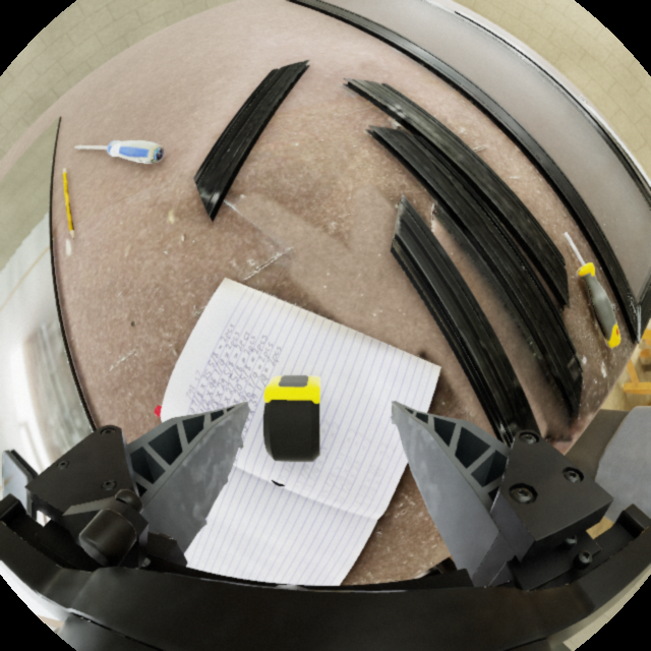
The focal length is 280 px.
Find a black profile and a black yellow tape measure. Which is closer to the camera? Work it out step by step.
Black profile: at (478, 361), depth ≈ 22.7 cm
Black yellow tape measure: at (293, 422), depth ≈ 16.6 cm
Comparison: 16.6 < 22.7
Closer to the camera: black yellow tape measure
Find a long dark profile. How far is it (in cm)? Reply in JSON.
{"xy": [525, 223], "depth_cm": 25.0}
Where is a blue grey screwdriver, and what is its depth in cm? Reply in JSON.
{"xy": [133, 149], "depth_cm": 24.9}
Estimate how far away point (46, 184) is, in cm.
27.5
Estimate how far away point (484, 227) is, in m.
0.247
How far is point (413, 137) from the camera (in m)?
0.264
